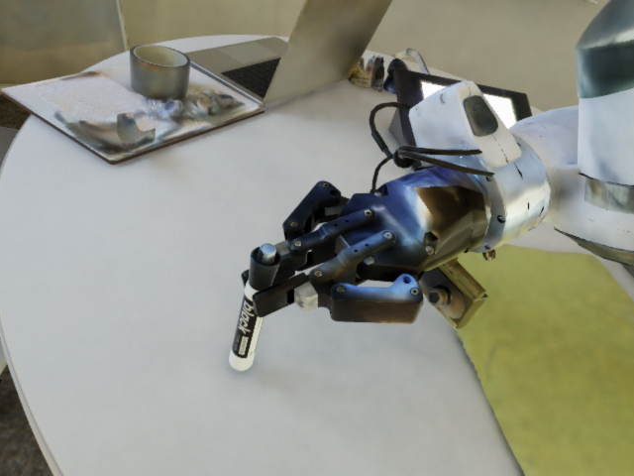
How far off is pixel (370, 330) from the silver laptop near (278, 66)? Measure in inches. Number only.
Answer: 17.6
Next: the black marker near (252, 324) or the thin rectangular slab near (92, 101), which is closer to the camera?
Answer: black marker
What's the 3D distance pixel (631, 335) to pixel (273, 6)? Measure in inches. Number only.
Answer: 75.8
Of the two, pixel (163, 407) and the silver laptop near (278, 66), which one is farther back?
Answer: silver laptop near (278, 66)
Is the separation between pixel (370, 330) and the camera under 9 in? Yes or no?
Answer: No.
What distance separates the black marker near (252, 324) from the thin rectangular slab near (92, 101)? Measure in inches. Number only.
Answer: 18.0
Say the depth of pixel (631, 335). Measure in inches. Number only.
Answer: 19.9
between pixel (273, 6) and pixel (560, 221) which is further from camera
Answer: pixel (273, 6)
